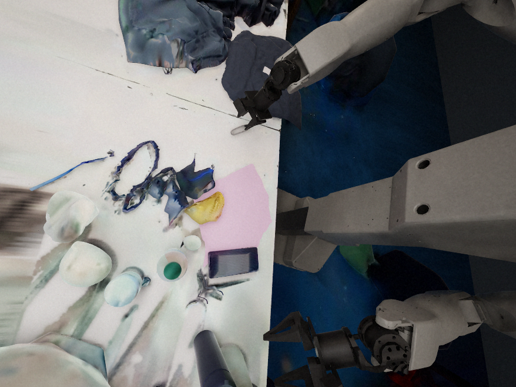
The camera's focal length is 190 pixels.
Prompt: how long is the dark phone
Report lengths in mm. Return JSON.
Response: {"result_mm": 171}

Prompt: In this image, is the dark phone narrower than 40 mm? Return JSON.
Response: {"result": false}

